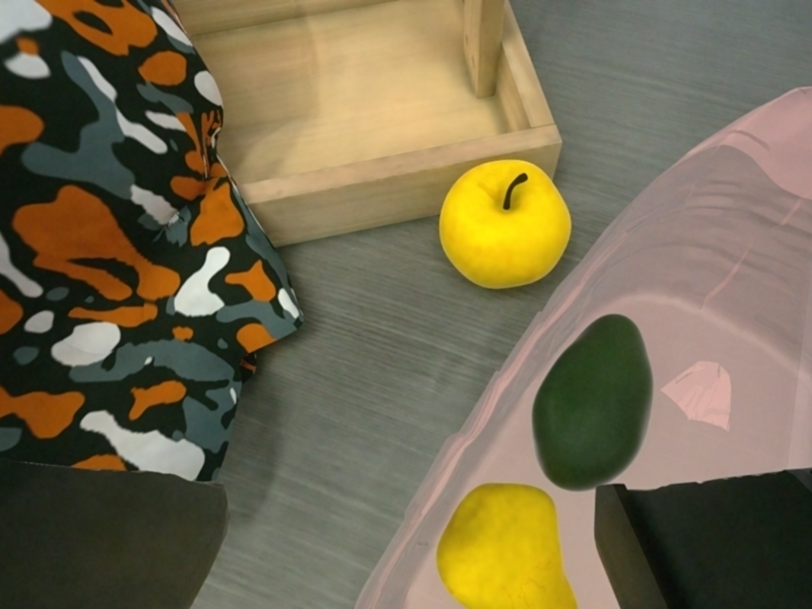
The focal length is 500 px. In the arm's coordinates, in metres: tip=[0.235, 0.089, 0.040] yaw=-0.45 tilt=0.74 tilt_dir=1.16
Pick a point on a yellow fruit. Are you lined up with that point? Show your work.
Yellow fruit: at (496, 222)
Where the gripper would land, going straight down: (434, 493)
Error right in the image ≈ 0.031 m
Error up in the image ≈ 0.142 m
Image right, in the arm's axes = (cos(yaw), sin(yaw)) = (cos(-0.45), sin(-0.45)) = (0.900, -0.435)
Image up, in the arm's axes = (-sin(yaw), cos(yaw)) = (0.435, 0.900)
Move = error right × image right + error up × image up = 0.031 × (0.900, -0.435) + 0.142 × (0.435, 0.900) = (0.090, 0.114) m
Goal = tip + move = (0.235, 0.089) + (0.090, 0.114) = (0.325, 0.203) m
Distance to move = √(0.090² + 0.114²) = 0.145 m
Lined up (within 0.02 m)? 0.145 ≥ 0.02, so no
